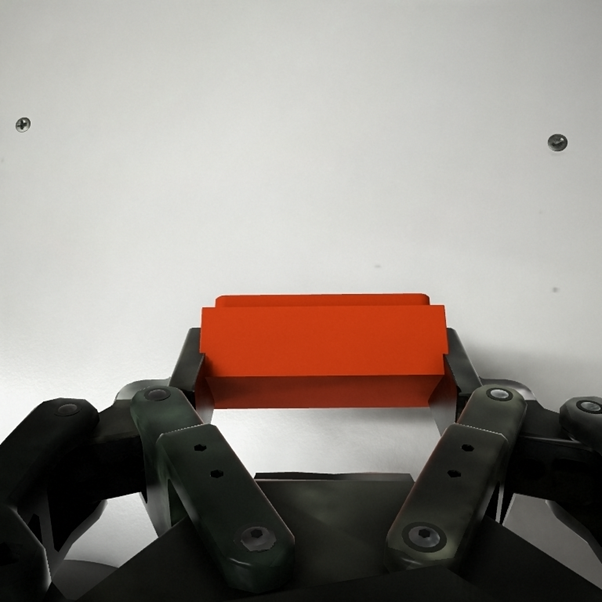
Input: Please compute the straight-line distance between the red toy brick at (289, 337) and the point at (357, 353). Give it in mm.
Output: ~18 millimetres
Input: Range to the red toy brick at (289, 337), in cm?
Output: ~18.5 centimetres
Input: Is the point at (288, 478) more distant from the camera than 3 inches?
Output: Yes
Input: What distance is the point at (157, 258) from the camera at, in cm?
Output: ~28.8 centimetres
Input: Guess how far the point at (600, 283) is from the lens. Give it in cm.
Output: ~25.4 centimetres
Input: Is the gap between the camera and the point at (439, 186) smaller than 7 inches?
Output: No
